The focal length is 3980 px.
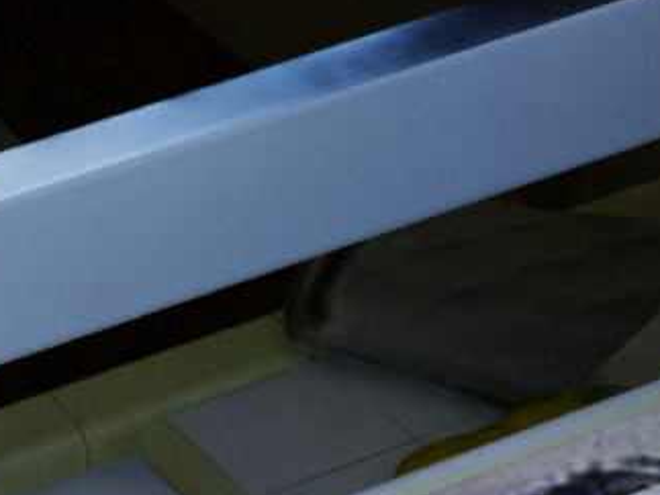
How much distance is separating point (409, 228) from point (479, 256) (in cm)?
5.5

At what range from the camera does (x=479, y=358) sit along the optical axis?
93.54 inches

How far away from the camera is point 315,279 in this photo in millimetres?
2442

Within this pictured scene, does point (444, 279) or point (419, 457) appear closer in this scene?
point (419, 457)

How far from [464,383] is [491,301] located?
66mm

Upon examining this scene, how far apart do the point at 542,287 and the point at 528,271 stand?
1.9cm

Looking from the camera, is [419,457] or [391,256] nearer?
[419,457]

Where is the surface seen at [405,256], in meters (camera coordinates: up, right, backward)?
(-0.006, 0.046, -2.442)

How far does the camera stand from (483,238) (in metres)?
2.468

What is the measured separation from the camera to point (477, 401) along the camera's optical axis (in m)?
2.356

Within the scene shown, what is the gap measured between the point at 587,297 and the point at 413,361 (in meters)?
0.117

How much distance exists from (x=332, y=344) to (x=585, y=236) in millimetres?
188

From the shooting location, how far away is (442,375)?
7.794 ft

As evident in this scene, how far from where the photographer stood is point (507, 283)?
242.5cm

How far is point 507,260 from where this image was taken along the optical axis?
8.021 ft

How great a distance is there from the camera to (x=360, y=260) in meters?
2.438

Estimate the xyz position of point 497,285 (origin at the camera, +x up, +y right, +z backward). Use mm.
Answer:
(-23, 102, -2423)

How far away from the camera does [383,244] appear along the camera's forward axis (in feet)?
8.055

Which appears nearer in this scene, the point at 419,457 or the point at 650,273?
the point at 419,457

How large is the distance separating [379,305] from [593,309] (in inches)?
5.11

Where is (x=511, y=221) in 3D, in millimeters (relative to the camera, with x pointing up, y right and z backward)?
(16, 114, -2495)
